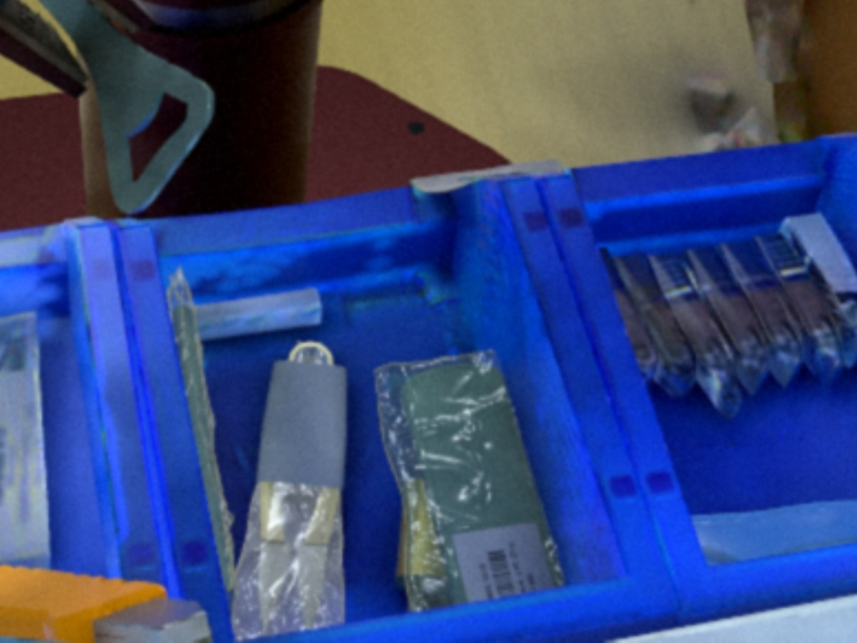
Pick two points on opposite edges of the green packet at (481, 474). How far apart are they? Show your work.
True span ≈ 3.9 cm
Edge pixels: (399, 488), (530, 466)
Span in pixels = √((530 − 399)² + (488 − 466)²) = 133 px
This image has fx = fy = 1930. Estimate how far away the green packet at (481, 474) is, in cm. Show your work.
Depth = focal length × true span / span in pixels = 1930 × 3.9 / 133 = 56.6 cm
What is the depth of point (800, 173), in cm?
62.7
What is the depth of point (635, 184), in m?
0.620
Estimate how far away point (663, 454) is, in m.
0.507
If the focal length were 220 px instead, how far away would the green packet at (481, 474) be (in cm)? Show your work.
Depth = focal length × true span / span in pixels = 220 × 3.9 / 133 = 6.5 cm
